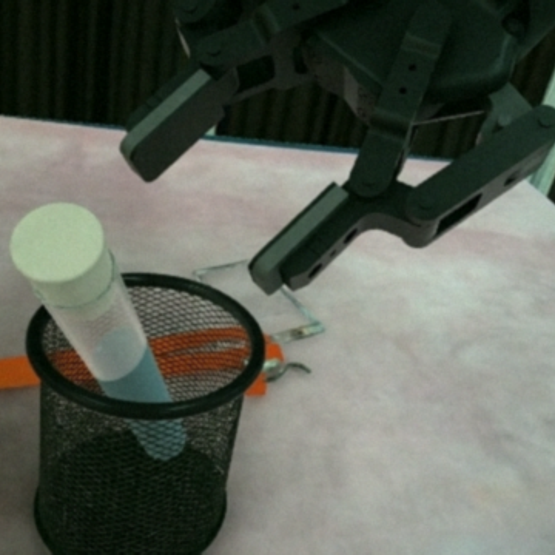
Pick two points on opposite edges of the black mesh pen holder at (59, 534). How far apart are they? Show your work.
Physical size ≈ 7.5 cm
Edges: (40, 413), (240, 413)
Size in pixels = 240 - 40 = 200 px
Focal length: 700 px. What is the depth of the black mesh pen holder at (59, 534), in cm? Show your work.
Depth = focal length · physical size / size in pixels = 700 · 7.5 / 200 = 26.2 cm
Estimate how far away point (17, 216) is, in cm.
51.6
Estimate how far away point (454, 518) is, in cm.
35.2
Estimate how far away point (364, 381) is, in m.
0.433
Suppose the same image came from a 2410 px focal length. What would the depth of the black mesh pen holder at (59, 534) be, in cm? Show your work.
Depth = focal length · physical size / size in pixels = 2410 · 7.5 / 200 = 90.4 cm
